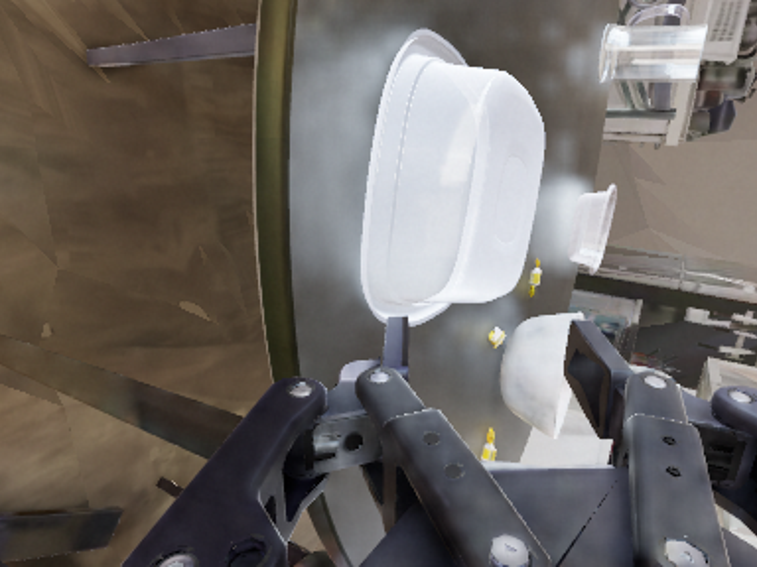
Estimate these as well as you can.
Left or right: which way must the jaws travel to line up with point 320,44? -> Left.
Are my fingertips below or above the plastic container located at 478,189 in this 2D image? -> Below.
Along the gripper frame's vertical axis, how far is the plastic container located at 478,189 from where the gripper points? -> 3.5 centimetres up.
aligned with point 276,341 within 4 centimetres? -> Nope.
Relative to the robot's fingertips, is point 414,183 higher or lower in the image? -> Higher.
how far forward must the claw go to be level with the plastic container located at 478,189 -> 9.3 centimetres.
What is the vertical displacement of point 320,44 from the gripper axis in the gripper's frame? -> 10.0 centimetres up.
